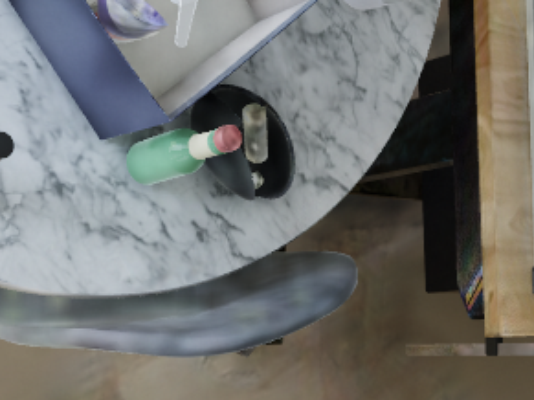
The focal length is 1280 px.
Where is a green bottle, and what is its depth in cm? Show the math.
Location: (177, 153)
Endpoints: (166, 132), (181, 175)
Size in the image = √((181 - 166)² + (175 - 132)²) = 46 px
Actual size ≈ 4.7 cm
Distance = focal length × actual size / size in the image = 1280 × 4.7 / 46 = 130.8 cm
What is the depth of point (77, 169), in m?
1.358
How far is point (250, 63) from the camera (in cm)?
148.0
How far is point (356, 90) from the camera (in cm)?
156.3
